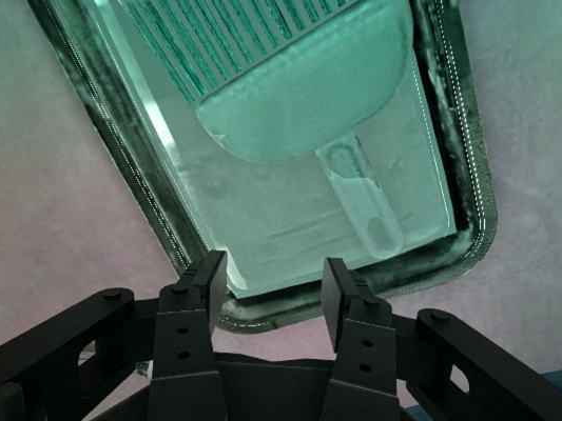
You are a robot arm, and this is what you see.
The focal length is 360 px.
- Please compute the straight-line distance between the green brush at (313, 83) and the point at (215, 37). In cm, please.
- I get 5.5 cm.
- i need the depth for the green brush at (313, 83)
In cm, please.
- Approximately 18.8 cm.
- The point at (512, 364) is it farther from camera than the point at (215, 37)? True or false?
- false
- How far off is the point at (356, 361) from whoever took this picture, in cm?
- Depth: 7.5 cm.
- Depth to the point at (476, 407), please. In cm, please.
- About 8.6 cm from the camera.
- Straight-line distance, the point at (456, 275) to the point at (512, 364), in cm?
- About 14.0 cm.
